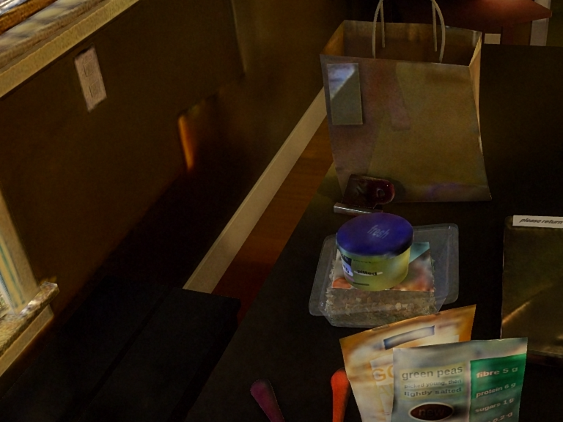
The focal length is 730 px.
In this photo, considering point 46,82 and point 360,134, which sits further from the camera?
point 46,82

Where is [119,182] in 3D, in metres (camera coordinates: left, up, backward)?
(0.375, 0.065, -1.682)

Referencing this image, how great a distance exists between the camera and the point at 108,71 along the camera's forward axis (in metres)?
1.586

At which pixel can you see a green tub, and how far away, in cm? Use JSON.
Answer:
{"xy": [385, 240], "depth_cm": 89.7}

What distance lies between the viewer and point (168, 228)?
6.315ft

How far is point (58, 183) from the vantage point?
4.829ft

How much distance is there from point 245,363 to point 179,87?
3.679 ft

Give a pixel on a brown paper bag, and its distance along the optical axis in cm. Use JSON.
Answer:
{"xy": [421, 129], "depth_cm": 105.5}

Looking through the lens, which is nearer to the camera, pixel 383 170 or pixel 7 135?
pixel 383 170

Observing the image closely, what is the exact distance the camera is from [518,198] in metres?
1.152

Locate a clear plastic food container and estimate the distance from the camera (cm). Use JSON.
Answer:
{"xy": [442, 276], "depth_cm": 92.6}

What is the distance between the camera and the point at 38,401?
4.306ft

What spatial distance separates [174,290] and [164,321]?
9.3 cm

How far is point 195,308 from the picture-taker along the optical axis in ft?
4.846

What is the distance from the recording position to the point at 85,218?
1.573 meters

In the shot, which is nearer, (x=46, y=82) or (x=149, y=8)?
(x=46, y=82)

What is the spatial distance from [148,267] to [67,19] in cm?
71.0

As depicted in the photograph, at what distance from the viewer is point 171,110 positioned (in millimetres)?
1863

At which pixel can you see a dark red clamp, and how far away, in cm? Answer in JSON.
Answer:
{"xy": [358, 192], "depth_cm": 114.3}

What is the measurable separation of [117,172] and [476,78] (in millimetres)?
931

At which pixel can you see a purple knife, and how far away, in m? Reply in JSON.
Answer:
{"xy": [270, 402], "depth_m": 0.859}

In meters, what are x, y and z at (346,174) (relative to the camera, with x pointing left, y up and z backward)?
(-0.103, 0.057, -1.150)
